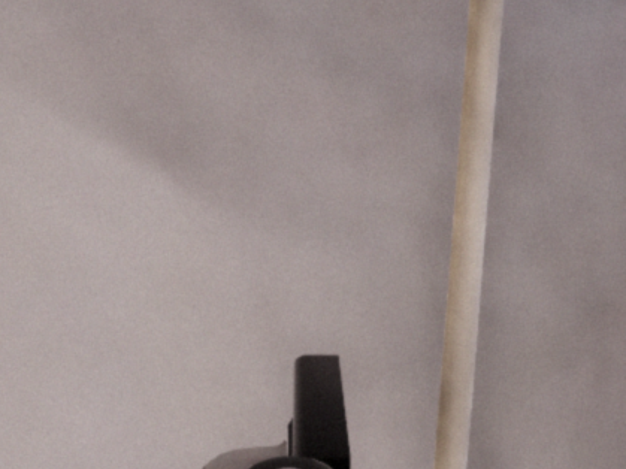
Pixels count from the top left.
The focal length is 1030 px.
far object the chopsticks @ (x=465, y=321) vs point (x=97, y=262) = point (x=97, y=262)
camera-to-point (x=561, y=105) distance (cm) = 20.9
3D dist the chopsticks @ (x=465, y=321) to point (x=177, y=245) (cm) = 7.1
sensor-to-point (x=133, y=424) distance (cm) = 20.2
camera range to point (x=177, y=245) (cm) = 20.7
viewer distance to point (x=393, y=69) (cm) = 21.1
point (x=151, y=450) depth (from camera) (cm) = 20.1
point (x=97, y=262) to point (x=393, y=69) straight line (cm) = 7.1
